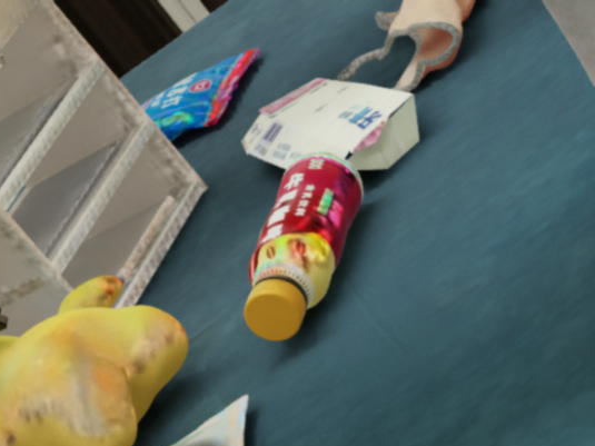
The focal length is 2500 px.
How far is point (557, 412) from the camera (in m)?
1.270
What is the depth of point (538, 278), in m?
1.416
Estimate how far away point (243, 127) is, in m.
2.030
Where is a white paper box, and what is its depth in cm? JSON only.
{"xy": [286, 125], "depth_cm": 184.5}
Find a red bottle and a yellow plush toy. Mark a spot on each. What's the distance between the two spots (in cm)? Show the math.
Red bottle: pixel (306, 194), depth ≈ 163.3 cm
Yellow plush toy: pixel (36, 398), depth ≈ 158.1 cm
Offset across the image ≈ 21.6 cm
Depth offset = 163.3 - 158.1 = 5.2 cm
Straight-line distance = sqrt(offset across the image^2 + depth offset^2) = sqrt(21.6^2 + 5.2^2) = 22.2 cm
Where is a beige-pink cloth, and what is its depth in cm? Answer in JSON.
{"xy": [425, 18], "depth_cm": 182.0}
